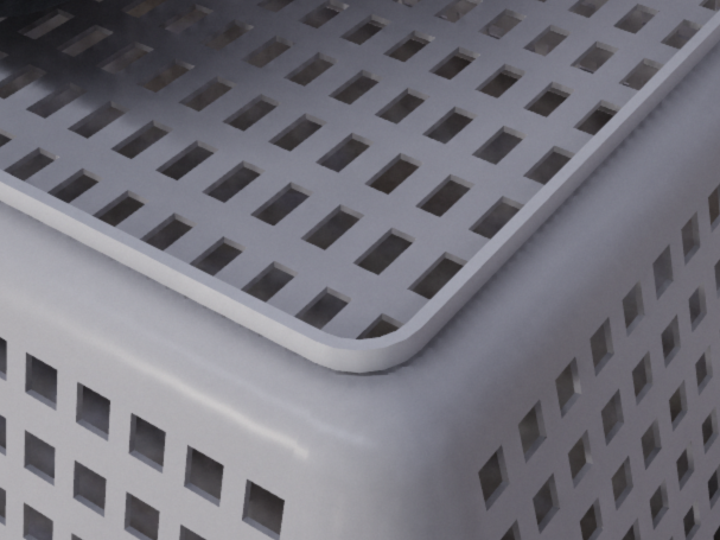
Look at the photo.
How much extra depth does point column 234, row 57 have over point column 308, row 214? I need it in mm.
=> 32 mm
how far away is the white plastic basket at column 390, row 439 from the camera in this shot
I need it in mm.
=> 166 mm
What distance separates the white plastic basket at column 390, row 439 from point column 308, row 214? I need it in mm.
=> 44 mm
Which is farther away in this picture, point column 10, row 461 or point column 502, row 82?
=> point column 502, row 82
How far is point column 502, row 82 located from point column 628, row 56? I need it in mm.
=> 179 mm
